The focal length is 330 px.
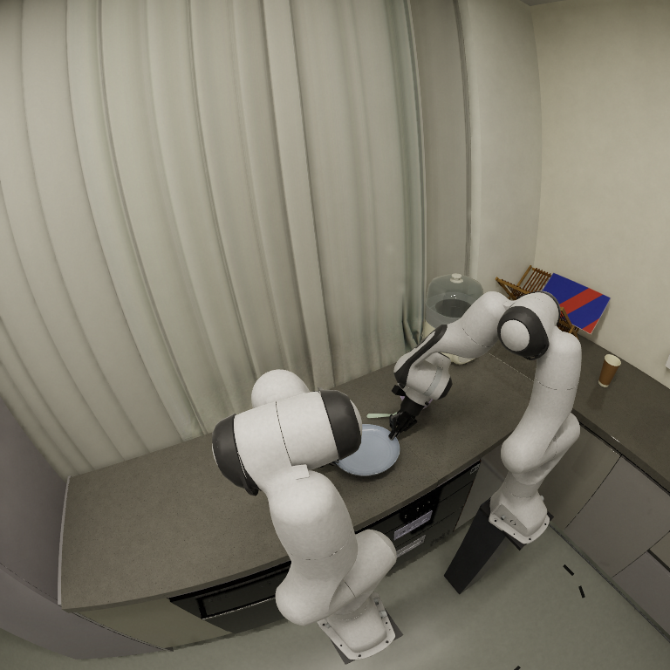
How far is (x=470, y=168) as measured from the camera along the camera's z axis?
51.00 inches

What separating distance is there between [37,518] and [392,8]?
2.293m

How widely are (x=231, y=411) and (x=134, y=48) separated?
1.381m

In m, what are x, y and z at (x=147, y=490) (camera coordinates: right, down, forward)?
(-0.696, 0.580, 1.010)

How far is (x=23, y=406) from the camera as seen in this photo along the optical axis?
2.819 feet

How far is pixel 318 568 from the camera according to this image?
398 millimetres

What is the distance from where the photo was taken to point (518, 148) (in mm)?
1327

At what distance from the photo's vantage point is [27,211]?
649 mm

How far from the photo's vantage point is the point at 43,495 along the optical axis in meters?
0.814

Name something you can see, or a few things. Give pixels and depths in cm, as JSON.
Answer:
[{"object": "cabinet door", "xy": [644, 516], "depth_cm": 80.8}, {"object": "curtain", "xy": [253, 162], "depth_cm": 92.7}]

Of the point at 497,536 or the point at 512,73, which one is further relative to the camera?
the point at 512,73

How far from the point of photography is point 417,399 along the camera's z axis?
3.428ft

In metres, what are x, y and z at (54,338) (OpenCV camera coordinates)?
(-0.942, 0.010, 0.840)

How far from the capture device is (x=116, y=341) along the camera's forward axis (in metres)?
0.967

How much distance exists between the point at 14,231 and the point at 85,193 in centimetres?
27.0

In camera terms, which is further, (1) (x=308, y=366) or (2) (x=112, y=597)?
(1) (x=308, y=366)

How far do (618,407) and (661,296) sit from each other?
1.953ft

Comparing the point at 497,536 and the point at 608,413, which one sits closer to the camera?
the point at 497,536
